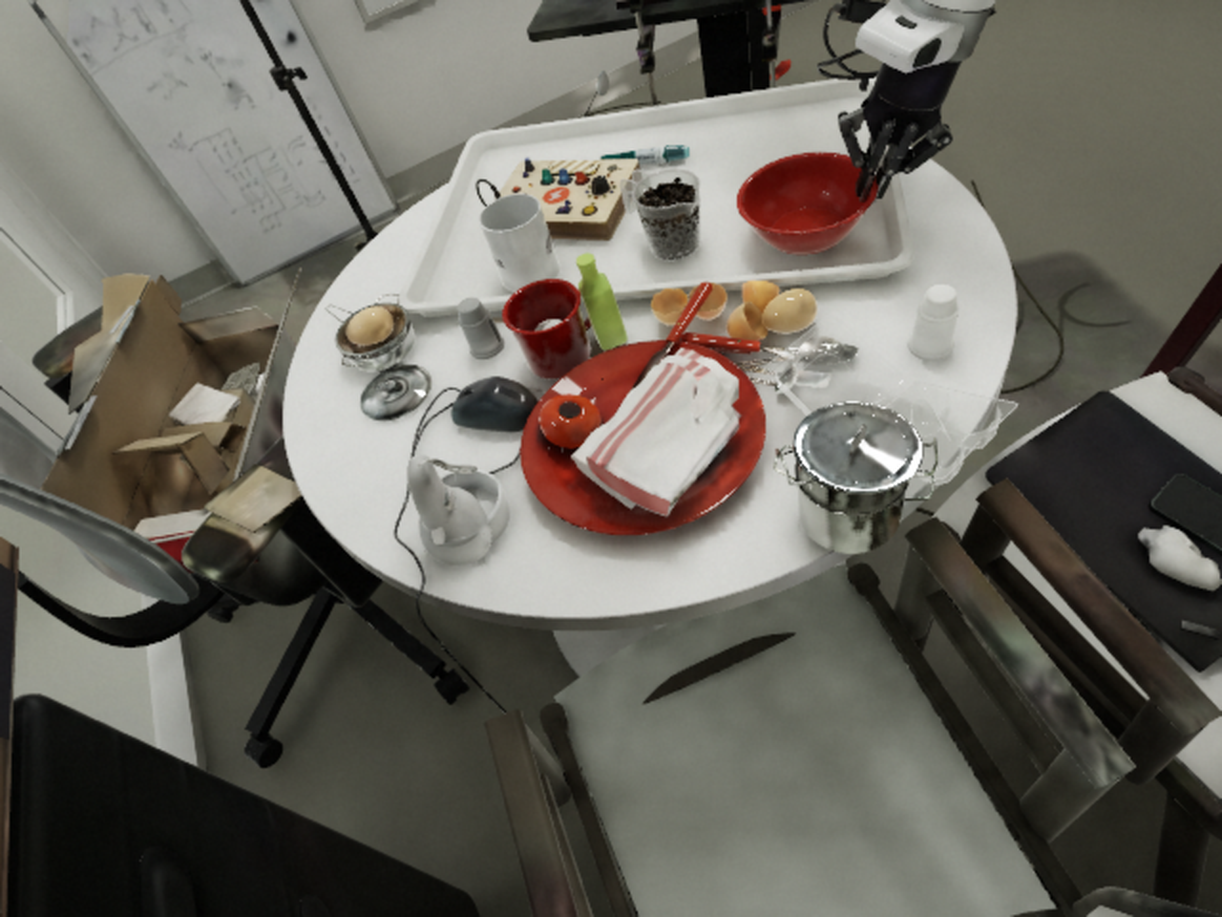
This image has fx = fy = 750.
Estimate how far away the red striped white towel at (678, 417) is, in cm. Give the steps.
True size ~ 16.2 cm
Opposite edges: (617, 492), (721, 366)
Apparent size = sqrt((721 - 617)**2 + (492 - 366)**2) = 163 px
Distance from the camera = focal length * true size / apparent size = 750 * 16.2 / 163 = 74.5 cm
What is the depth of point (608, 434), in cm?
71.5
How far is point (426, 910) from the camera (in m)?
1.007
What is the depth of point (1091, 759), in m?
0.671
